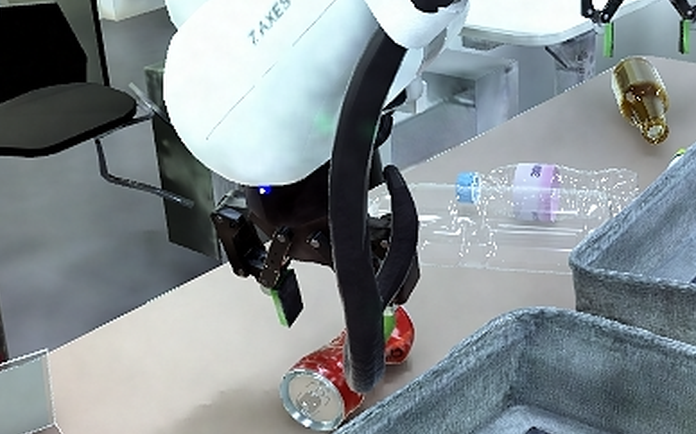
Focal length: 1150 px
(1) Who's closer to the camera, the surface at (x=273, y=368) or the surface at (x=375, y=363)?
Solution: I'd say the surface at (x=375, y=363).
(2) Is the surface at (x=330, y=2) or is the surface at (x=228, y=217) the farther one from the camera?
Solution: Farther: the surface at (x=228, y=217)
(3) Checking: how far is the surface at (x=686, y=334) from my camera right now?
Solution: Its depth is about 0.797 metres.
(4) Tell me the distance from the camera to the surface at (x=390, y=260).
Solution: 0.705 metres, roughly.
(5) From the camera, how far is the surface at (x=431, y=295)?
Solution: The depth is 0.982 metres.
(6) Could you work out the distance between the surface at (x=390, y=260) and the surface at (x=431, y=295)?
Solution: 0.284 metres
